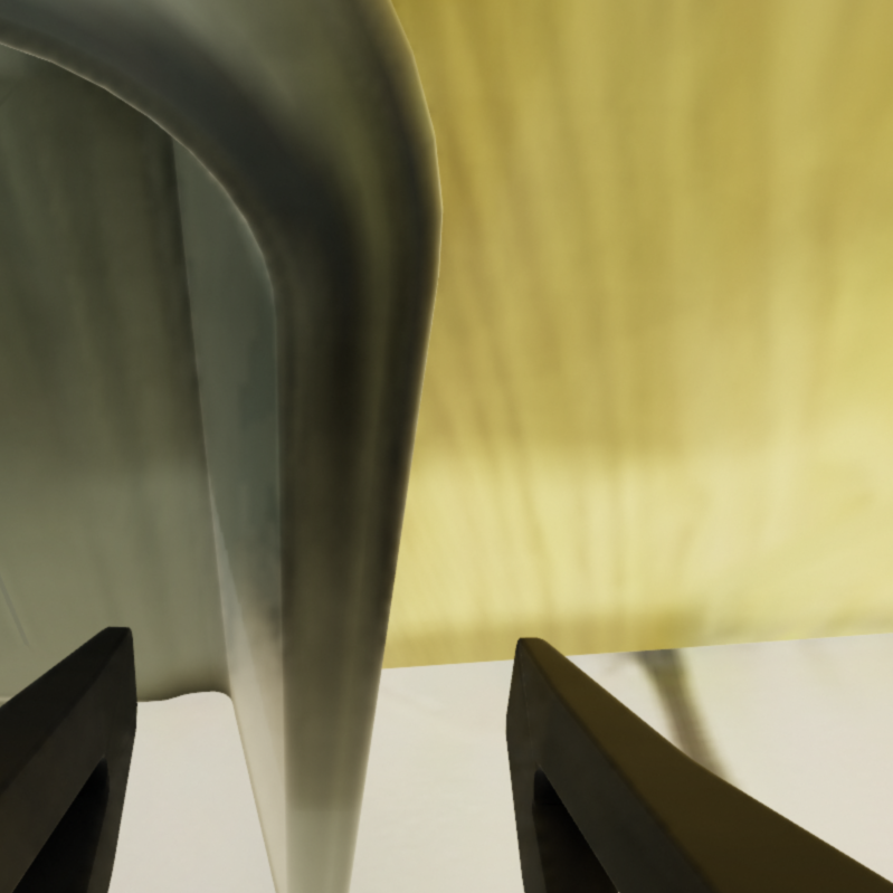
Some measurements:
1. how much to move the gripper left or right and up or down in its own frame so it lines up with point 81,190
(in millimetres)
Go 29 mm left and 52 mm up.
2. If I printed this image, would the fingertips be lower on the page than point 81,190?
Yes.
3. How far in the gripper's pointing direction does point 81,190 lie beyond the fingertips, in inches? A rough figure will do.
I'd say 1 in.
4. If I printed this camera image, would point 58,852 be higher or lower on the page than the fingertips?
Point 58,852 is lower in the camera image.
